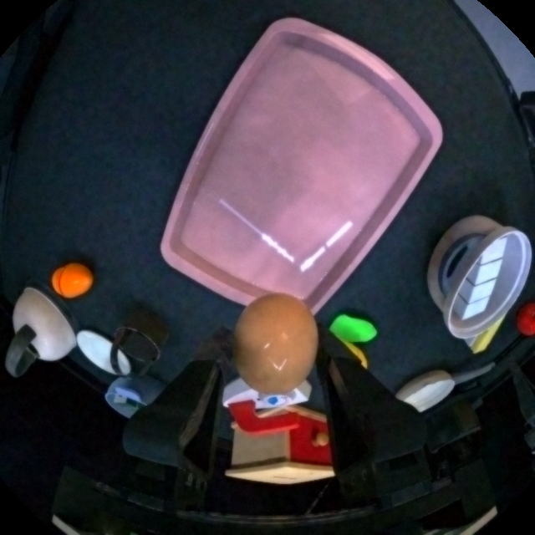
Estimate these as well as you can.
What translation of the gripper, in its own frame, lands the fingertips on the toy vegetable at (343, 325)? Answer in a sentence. The hand-frame displacement from the fingertips to the toy vegetable at (343, 325) is 7.6 cm to the right, 7.3 cm down and 7.9 cm forward.
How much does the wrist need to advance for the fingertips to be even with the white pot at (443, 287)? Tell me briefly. Roughly 3.0 cm ahead of the tips.
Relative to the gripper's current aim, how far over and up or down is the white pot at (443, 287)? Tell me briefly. Roughly 13.4 cm to the right and 0.5 cm up.
